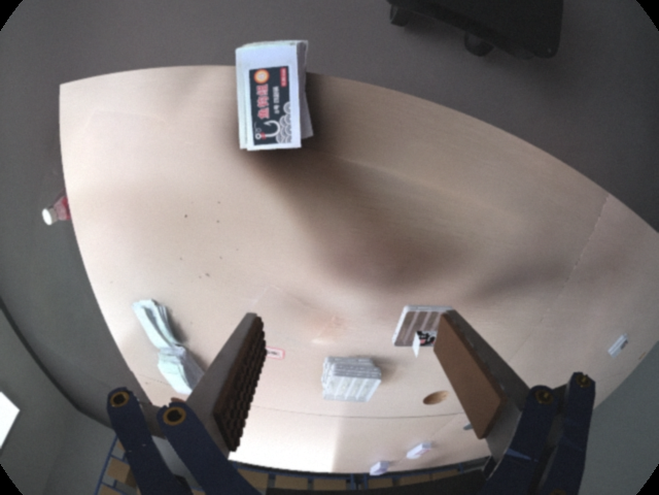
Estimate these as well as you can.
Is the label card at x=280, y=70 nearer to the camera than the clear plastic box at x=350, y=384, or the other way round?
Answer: the label card
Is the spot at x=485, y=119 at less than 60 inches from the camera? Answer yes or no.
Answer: yes
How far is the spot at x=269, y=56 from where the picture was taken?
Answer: approximately 6.4 inches
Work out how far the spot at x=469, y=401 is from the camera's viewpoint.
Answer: approximately 2.9 inches
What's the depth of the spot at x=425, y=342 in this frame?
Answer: approximately 12.8 inches
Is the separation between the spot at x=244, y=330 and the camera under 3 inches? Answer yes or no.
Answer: no
